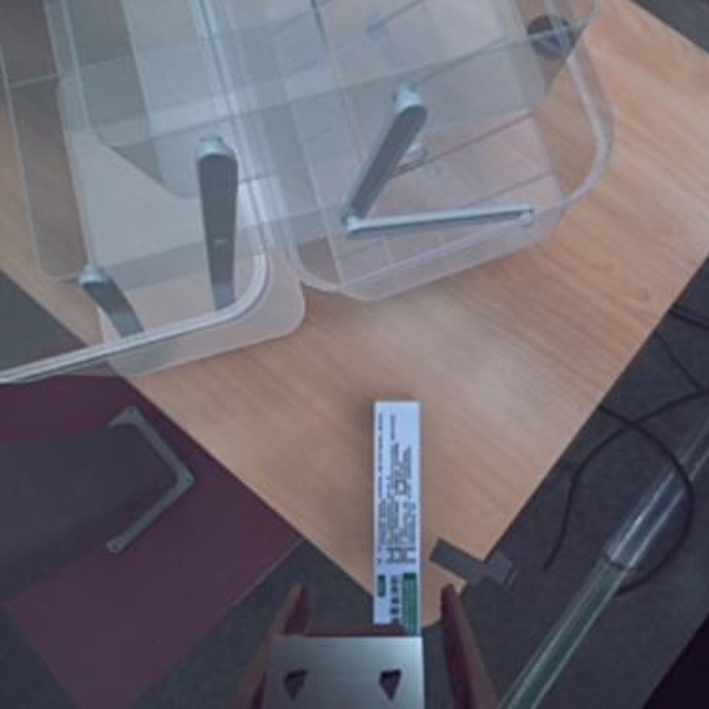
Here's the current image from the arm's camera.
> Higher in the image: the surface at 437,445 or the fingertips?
the surface at 437,445
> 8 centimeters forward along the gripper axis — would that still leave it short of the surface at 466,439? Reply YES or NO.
YES
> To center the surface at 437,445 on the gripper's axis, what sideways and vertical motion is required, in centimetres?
right by 4.7, then up by 4.3
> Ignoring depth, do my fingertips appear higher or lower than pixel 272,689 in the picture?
higher
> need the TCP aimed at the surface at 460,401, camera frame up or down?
up
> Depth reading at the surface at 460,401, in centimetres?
27.8
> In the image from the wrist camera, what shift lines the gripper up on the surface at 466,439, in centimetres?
right by 7.2, then up by 4.7
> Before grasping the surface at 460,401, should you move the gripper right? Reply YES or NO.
YES
